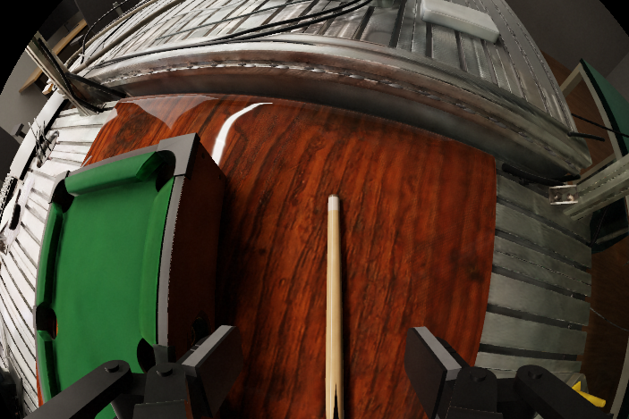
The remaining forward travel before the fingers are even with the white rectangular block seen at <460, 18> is 12.6 centimeters.
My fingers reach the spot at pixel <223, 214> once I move 10.2 centimeters left, 6.2 centimeters up and 13.3 centimeters forward.
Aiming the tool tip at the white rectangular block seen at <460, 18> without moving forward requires 17.1 centimeters right and 32.7 centimeters up.
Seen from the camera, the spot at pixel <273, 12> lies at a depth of 22.6 centimeters.
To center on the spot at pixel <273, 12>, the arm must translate left.
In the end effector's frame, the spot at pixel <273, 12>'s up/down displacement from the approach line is 34.1 centimeters up.
